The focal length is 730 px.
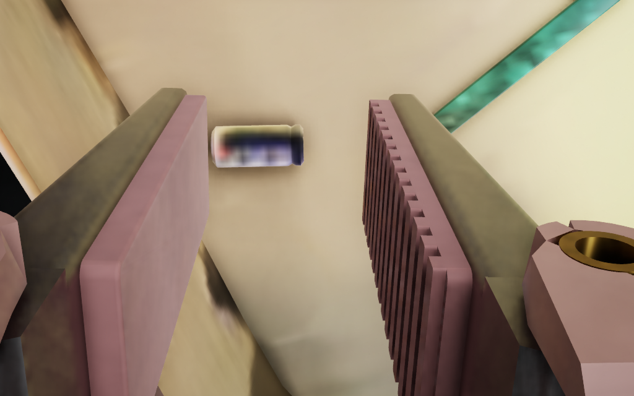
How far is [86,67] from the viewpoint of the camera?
0.14 meters

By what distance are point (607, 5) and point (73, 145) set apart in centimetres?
10.3

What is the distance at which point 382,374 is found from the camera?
174 millimetres

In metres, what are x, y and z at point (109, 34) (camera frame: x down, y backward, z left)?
(-0.032, -0.143, 0.041)

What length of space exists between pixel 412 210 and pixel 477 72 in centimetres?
8.7

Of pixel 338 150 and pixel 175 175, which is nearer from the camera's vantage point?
pixel 175 175

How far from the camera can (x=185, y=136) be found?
0.288 feet

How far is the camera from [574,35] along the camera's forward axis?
143 mm

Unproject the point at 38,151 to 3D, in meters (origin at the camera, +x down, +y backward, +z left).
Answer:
(-0.007, -0.111, 0.042)

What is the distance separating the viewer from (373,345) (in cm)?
17.1

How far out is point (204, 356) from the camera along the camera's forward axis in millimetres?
140

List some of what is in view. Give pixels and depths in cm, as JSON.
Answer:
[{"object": "capacitor", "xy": [290, 139], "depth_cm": 14.4}, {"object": "thin green strip", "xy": [574, 14], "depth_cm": 14.1}]

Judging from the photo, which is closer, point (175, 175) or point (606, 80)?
point (175, 175)

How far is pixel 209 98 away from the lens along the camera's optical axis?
14.8cm

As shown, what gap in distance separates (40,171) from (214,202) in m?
0.05

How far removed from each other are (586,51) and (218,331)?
0.09 meters

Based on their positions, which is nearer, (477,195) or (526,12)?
(477,195)

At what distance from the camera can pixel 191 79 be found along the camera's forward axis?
0.15 meters
